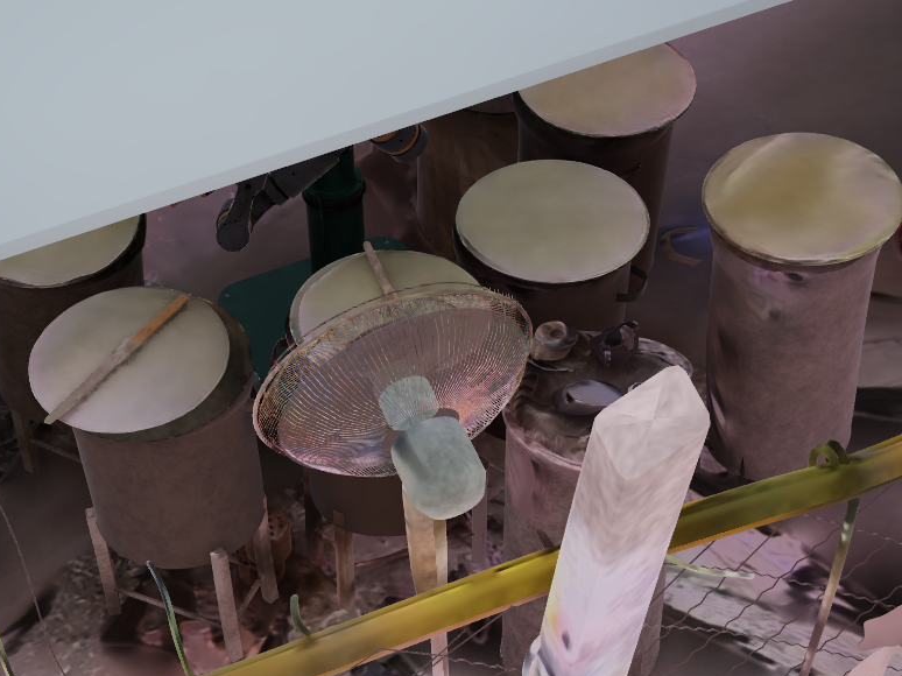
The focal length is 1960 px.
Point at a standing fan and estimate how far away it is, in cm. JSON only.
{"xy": [417, 402], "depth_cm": 326.3}
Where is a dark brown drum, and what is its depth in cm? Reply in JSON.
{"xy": [187, 519], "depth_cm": 401.7}
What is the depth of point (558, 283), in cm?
397.5
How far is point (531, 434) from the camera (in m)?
3.707
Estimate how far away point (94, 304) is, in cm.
401.9
